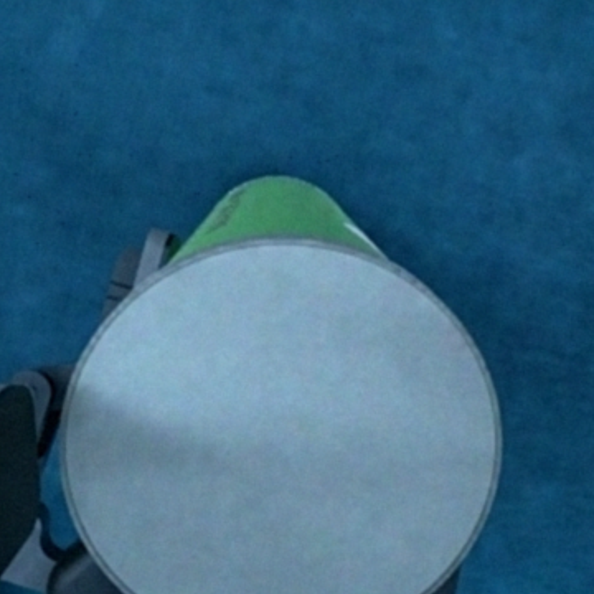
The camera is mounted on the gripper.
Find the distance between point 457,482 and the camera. 11.4 cm
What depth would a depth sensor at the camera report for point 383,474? 11.3 cm
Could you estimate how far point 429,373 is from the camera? 11.0 cm
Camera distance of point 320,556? 11.6 cm
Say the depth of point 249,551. 11.6 cm
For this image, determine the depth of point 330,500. 11.4 cm
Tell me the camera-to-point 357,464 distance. 11.3 cm
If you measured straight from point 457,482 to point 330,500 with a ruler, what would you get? 2.1 cm
